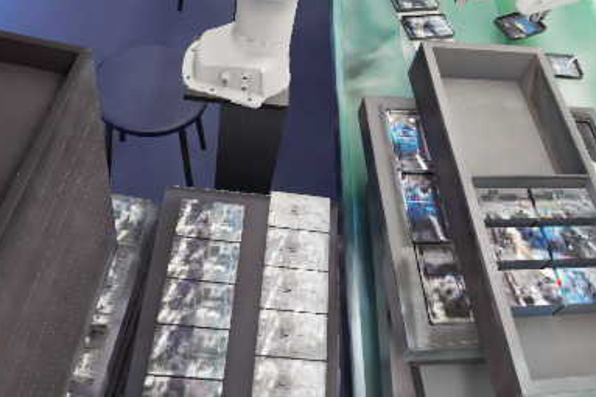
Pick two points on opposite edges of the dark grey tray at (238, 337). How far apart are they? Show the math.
True span ≈ 30.5 cm
Edges: (143, 291), (339, 291)
Apparent span = 339 − 143 = 196 px
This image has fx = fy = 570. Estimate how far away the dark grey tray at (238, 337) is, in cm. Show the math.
Depth = focal length × true span / apparent span = 570 × 30.5 / 196 = 88.7 cm
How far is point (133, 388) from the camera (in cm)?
79.0
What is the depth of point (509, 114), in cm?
98.1
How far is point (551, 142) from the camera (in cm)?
93.3
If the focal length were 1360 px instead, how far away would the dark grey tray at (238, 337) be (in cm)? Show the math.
Depth = focal length × true span / apparent span = 1360 × 30.5 / 196 = 211.6 cm
